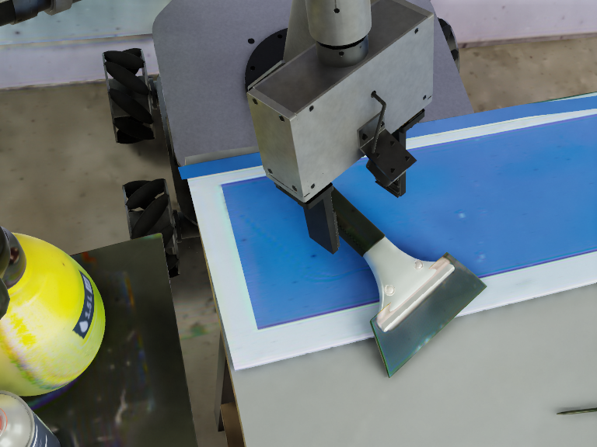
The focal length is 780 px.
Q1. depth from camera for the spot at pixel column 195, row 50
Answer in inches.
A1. 52.8 in

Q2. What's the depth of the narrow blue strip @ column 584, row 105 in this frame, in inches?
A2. 32.0 in

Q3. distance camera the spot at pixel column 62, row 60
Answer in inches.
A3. 65.5 in

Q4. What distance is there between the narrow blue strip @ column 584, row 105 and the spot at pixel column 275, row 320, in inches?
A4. 16.0 in

